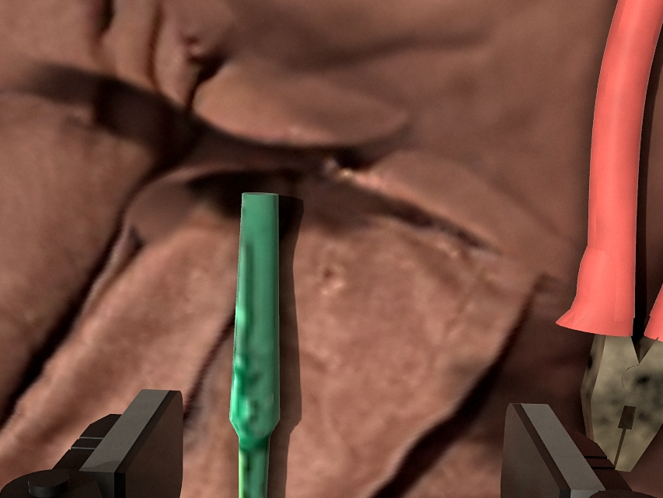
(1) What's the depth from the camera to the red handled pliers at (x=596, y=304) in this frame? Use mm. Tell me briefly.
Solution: The red handled pliers at (x=596, y=304) sit 249mm from the camera.
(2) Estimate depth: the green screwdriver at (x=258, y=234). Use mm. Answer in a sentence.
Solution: Looking through the camera, the green screwdriver at (x=258, y=234) is about 244mm away.
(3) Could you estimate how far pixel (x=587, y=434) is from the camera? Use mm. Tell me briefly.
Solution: The depth of pixel (x=587, y=434) is 264mm.
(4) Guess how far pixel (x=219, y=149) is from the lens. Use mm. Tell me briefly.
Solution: Pixel (x=219, y=149) lies at roughly 255mm from the camera.
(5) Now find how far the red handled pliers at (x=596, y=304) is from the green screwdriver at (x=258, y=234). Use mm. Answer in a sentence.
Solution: A straight line from the green screwdriver at (x=258, y=234) to the red handled pliers at (x=596, y=304) would be 105mm long.
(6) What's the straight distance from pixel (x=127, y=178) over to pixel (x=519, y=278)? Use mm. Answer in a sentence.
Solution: The vector from pixel (x=127, y=178) to pixel (x=519, y=278) has a length of 127mm.
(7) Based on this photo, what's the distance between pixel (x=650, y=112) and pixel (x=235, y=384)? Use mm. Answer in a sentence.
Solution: The vector from pixel (x=650, y=112) to pixel (x=235, y=384) has a length of 154mm.
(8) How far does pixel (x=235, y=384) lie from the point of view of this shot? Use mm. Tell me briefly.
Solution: The camera's distance to pixel (x=235, y=384) comes out to 252mm.
